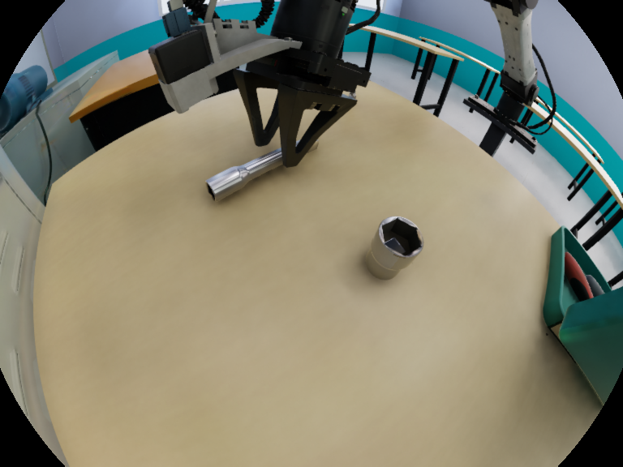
When the point at [469, 160] and the large silver socket near [397, 253] are compared by camera distance, the farther is the point at [469, 160].
The point at [374, 407] is at a depth of 11.0 cm.
Measured from the camera, the closer of the point at [440, 149] and the point at [92, 190] is the point at [92, 190].
Of the two, the point at [257, 283] and the point at [92, 199], the one nearest the camera is the point at [257, 283].
Taking depth into account, the point at [374, 407] and the large silver socket near [397, 253] are 9.6 cm apart.
The Euclidean distance from the point at [257, 283] to the point at [469, 160] measures 31.9 cm.
In this image, the depth of the point at [455, 138] is roughly 30.4 cm.
